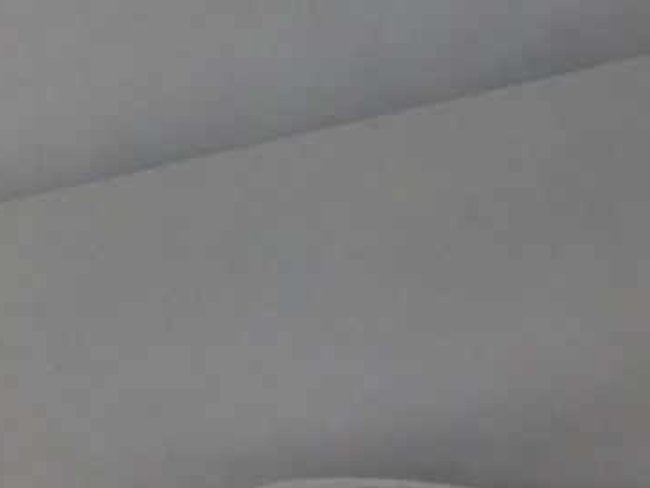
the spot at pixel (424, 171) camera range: 7 ft
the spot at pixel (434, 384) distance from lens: 7 ft
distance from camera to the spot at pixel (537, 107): 7 ft
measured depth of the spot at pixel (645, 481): 6 ft
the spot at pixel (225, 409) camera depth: 6 ft
